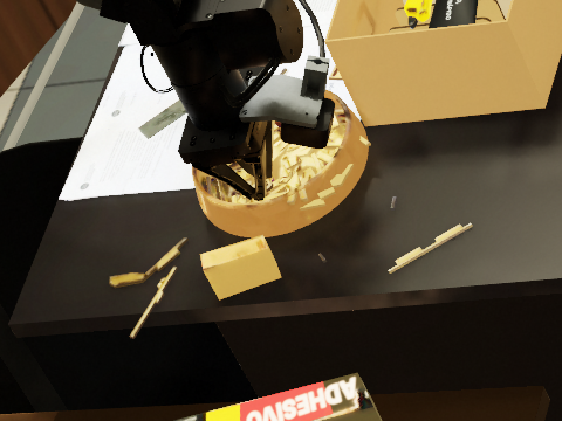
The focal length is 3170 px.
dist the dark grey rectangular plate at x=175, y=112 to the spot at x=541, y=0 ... 1.3 ft
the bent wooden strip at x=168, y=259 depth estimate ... 9.4 ft
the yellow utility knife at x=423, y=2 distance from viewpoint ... 9.3 ft
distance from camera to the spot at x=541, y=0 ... 9.2 ft
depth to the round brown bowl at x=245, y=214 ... 9.2 ft
